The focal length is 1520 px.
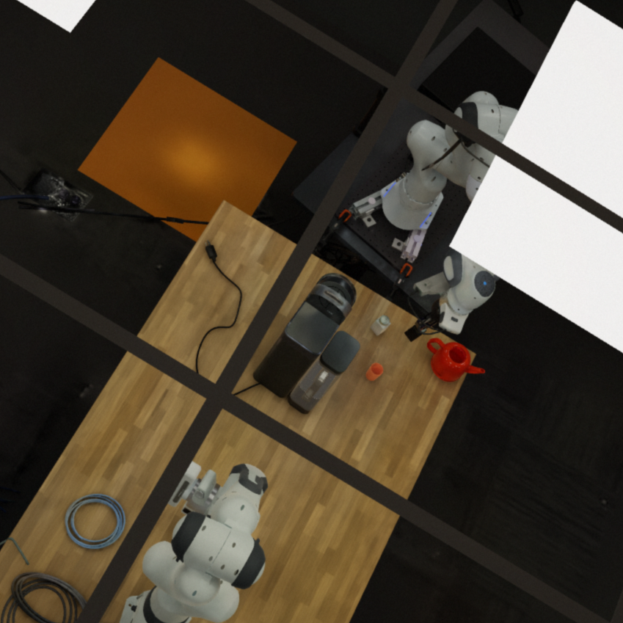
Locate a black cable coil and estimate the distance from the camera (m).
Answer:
(75, 593), 3.943 m

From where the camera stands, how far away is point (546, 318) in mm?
5773

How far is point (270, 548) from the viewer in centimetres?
419.1

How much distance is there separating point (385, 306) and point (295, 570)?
2.991 feet

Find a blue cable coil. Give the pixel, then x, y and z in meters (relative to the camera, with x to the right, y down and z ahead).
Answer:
(78, 541), at (-0.615, 0.607, 4.008)

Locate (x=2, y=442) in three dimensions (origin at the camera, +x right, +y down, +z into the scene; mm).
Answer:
(-987, 417, 4857)

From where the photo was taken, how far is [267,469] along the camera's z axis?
429.4cm

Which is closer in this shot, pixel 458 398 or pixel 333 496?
pixel 333 496

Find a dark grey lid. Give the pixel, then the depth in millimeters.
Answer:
(334, 361), 4161 millimeters

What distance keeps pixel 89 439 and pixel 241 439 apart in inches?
17.13

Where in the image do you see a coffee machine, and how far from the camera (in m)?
(331,295), 4.108 m

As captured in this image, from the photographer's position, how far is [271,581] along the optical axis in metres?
4.150

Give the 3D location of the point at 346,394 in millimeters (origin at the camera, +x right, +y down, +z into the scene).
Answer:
(104, 244, 4485)

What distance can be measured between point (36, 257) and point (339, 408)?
52.66 inches

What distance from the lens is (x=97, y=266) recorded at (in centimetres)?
524.8

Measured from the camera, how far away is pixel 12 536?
3.971 metres

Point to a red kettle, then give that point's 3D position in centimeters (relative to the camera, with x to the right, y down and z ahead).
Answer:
[442, 359], at (39.0, 14.3, 456.2)

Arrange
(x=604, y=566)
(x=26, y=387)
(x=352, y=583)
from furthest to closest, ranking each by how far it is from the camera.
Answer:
(x=604, y=566) > (x=26, y=387) > (x=352, y=583)

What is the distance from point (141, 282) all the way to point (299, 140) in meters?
0.911

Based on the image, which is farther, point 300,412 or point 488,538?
point 488,538

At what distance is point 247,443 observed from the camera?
4.309 metres

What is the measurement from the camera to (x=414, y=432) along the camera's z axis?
4.503 m
